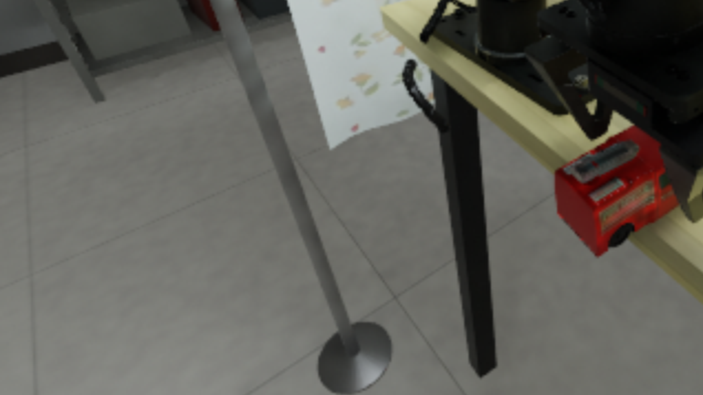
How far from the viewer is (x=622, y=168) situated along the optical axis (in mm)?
246

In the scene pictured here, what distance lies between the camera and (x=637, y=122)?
185mm

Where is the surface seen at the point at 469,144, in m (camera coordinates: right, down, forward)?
(0.153, -0.064, 0.620)

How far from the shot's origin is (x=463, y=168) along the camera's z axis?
2.106 feet

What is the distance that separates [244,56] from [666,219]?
1.698ft

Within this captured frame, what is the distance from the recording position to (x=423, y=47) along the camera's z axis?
1.563 feet

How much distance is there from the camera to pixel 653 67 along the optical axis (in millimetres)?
172

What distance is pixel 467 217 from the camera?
2.307 ft

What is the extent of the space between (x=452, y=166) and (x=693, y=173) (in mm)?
481

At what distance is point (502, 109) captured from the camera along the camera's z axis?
37.3 centimetres

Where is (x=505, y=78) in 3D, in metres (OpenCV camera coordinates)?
(0.129, -0.097, 0.394)

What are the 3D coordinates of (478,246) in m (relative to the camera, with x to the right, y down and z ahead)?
(0.197, 0.075, 0.753)

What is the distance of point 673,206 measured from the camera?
10.24 inches

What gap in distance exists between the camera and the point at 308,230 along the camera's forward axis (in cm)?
84.6
